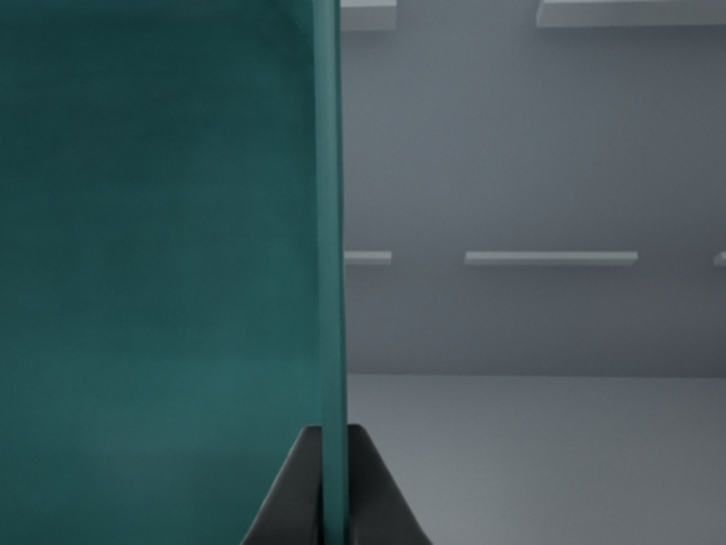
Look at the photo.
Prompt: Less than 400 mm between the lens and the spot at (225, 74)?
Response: Yep

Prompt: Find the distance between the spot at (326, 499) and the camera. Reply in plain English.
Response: 79 mm from the camera.

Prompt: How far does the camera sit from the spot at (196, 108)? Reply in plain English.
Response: The depth is 221 mm.

